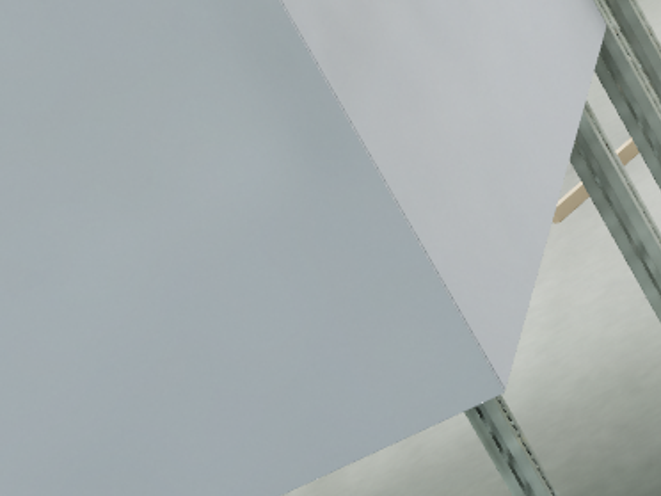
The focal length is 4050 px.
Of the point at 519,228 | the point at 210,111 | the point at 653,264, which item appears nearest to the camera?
the point at 210,111

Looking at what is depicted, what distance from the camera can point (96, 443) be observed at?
3.633 metres

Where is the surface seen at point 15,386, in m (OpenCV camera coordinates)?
(-0.283, 0.124, 3.625)

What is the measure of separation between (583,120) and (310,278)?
80.3 cm

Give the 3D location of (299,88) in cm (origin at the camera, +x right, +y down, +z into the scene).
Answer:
(-2.7, -13.7, 348.2)

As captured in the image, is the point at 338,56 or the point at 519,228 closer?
the point at 338,56

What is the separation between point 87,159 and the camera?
3.535m

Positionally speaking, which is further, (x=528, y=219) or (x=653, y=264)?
(x=653, y=264)

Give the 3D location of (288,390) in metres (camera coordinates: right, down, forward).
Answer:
(-0.037, 0.126, 3.586)

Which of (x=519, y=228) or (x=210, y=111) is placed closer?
(x=210, y=111)

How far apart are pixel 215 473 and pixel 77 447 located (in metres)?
0.128

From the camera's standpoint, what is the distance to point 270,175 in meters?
3.515

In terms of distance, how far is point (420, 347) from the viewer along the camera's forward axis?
3552mm

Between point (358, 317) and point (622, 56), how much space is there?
3.455ft

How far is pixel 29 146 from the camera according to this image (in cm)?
353.9

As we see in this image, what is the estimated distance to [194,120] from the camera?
350.7cm

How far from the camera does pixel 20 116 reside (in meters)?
3.530

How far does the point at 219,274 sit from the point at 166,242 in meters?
0.055

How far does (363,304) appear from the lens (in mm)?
3546

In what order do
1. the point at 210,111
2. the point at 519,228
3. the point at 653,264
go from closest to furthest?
the point at 210,111, the point at 519,228, the point at 653,264

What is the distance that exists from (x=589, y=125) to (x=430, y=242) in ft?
2.506

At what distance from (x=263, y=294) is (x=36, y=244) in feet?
0.677

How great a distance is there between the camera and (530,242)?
384.0cm
